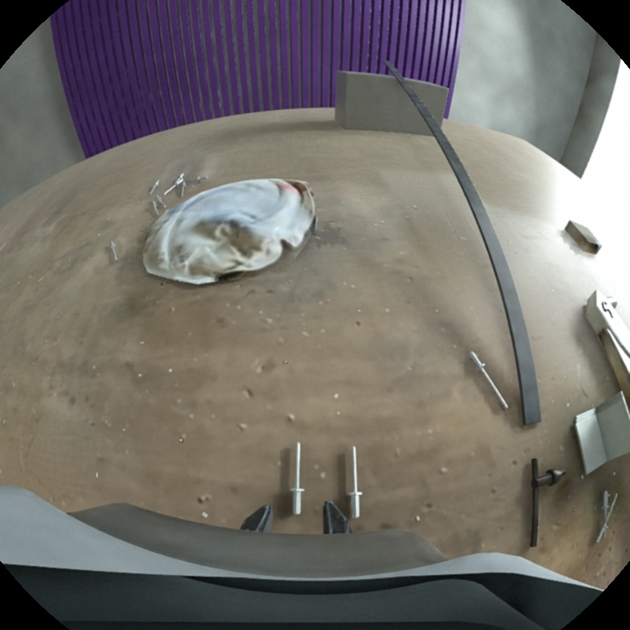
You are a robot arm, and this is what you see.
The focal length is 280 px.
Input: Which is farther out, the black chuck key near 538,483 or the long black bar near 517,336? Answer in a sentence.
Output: I think the long black bar.
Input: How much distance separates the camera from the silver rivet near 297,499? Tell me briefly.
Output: 119mm.
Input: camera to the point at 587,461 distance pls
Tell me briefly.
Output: About 108mm.
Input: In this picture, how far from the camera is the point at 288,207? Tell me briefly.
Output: Somewhere near 224mm.
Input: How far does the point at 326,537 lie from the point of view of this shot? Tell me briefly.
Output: Close to 21mm.
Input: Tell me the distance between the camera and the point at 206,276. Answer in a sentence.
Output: The camera is 215mm from the point at 206,276.
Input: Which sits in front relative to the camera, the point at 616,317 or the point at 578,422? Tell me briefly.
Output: The point at 578,422, by the look of it.
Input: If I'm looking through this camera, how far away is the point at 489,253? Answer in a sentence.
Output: The depth is 196mm.
